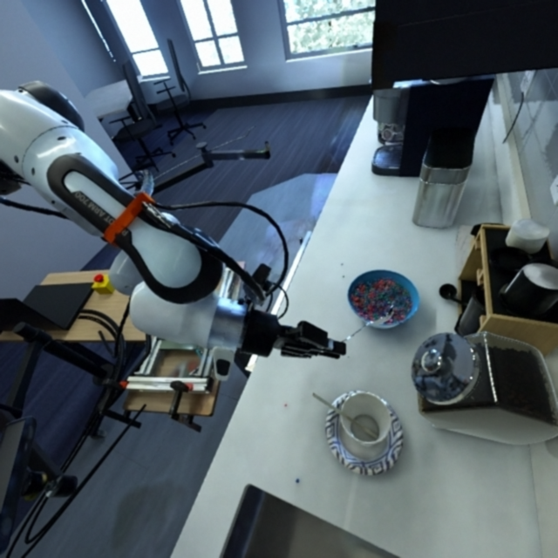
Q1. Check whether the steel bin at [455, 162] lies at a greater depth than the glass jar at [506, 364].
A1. yep

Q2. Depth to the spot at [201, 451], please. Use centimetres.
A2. about 143.6 cm

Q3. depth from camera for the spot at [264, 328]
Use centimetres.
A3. about 44.1 cm

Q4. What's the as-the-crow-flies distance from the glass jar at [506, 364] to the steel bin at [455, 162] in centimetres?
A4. about 56.9 cm

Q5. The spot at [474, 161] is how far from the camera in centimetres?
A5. about 109.9 cm

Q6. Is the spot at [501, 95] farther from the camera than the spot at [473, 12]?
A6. yep

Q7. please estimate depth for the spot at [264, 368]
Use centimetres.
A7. about 73.2 cm

